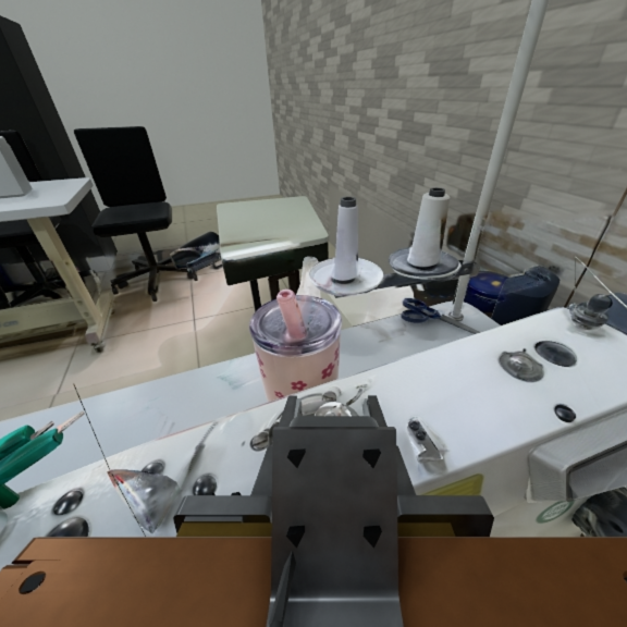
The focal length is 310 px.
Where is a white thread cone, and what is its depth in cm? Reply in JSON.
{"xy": [344, 249], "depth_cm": 46.4}
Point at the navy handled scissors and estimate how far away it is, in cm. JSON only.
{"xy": [421, 308], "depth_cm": 63.3}
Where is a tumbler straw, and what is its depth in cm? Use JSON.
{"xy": [284, 303], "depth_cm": 26.4}
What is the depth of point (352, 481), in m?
0.068
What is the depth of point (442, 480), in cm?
16.7
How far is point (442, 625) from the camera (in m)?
0.063
